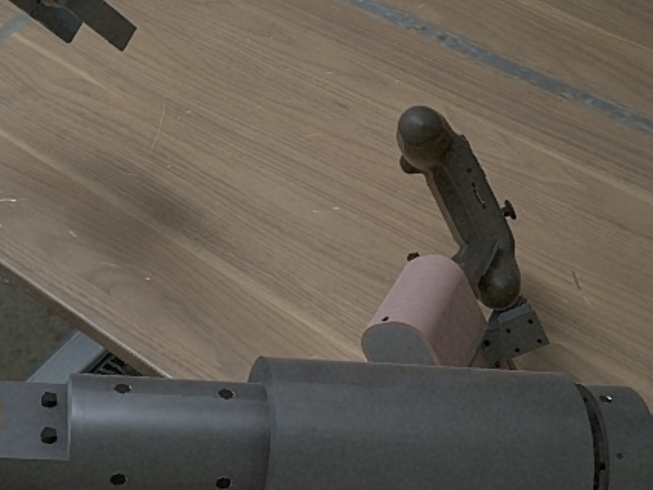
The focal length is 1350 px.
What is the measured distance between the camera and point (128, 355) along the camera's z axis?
1.116 m

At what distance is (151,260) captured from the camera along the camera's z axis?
3.851 feet

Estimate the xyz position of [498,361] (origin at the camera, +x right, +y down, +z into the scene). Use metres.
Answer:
(0.115, 0.078, 0.910)

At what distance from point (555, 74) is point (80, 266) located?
1.599 feet

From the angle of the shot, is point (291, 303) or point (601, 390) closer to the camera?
point (601, 390)

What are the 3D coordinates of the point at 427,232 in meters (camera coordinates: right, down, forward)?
(0.088, -0.011, 1.174)

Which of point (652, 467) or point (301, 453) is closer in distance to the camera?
point (301, 453)

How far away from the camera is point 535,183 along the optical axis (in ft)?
3.952

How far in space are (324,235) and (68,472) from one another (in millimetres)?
755

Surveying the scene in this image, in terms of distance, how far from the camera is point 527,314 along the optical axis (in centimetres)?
90.5

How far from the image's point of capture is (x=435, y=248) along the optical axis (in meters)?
1.162

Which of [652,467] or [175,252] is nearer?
[652,467]

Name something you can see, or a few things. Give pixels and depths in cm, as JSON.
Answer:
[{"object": "black game controller", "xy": [454, 154], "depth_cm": 99.8}]

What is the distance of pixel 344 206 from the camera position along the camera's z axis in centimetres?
120.1

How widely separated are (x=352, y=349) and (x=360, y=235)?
4.86 inches

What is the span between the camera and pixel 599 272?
1133 mm

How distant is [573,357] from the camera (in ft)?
3.535

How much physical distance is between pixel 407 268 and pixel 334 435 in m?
0.467
